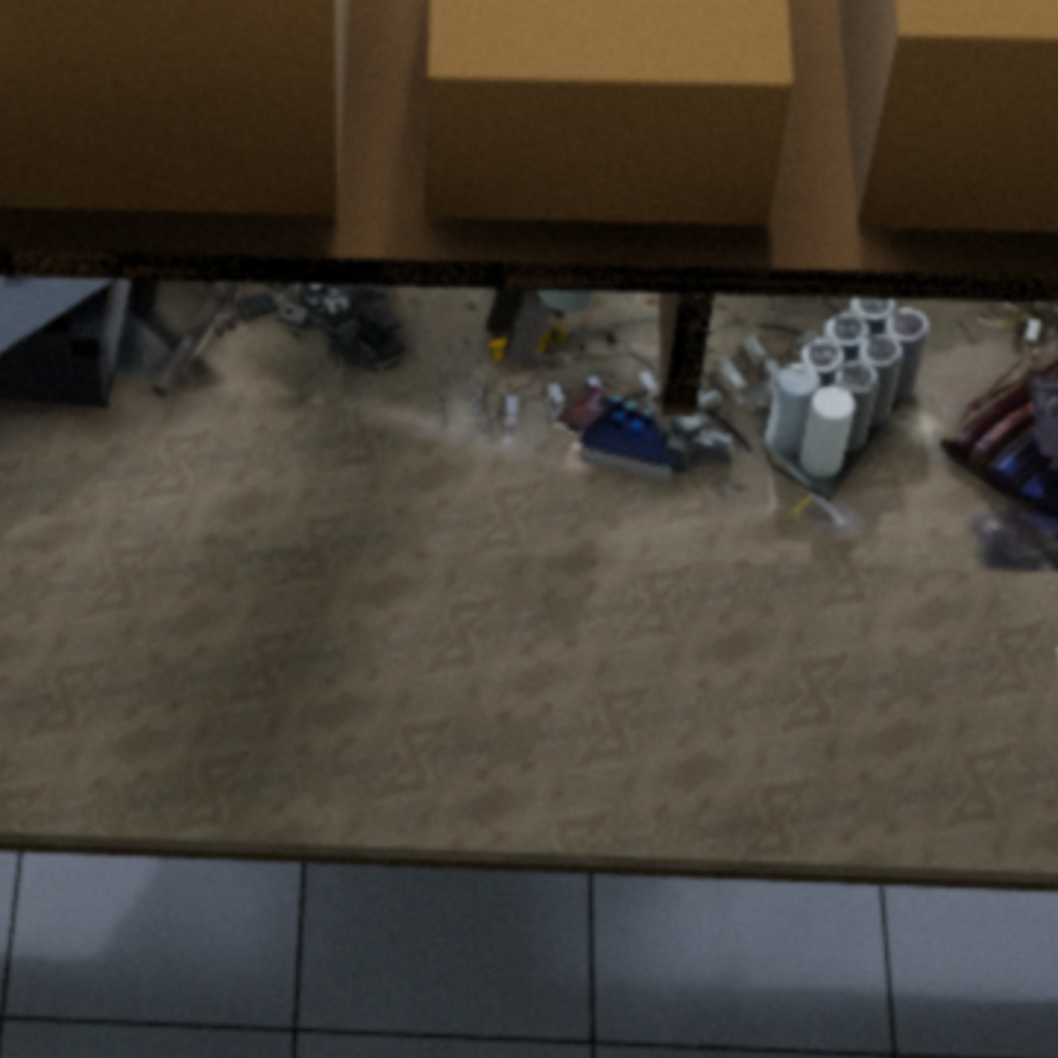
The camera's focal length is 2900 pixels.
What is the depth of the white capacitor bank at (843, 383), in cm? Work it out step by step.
Real size: about 17.3 cm
Edges: (778, 471), (902, 307)
Apparent size = sqrt((902 - 778)^2 + (471 - 307)^2) = 206 px
Distance = focal length * real size / apparent size = 2900 * 17.3 / 206 = 243.5 cm
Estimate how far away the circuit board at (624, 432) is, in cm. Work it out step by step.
Real size: about 9.4 cm
Edges: (560, 416), (667, 443)
Apparent size = sqrt((667 - 560)^2 + (443 - 416)^2) = 110 px
Distance = focal length * real size / apparent size = 2900 * 9.4 / 110 = 247.8 cm
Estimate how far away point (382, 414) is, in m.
2.532
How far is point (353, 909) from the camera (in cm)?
310.4
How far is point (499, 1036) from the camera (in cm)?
301.4
